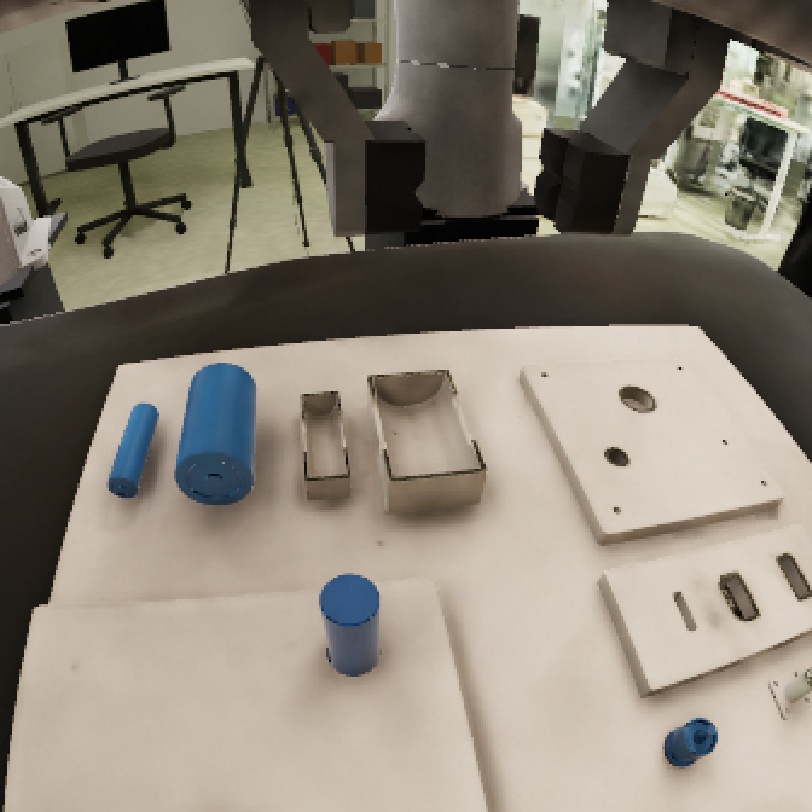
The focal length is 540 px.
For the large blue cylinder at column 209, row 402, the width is 3.1 centimeters.
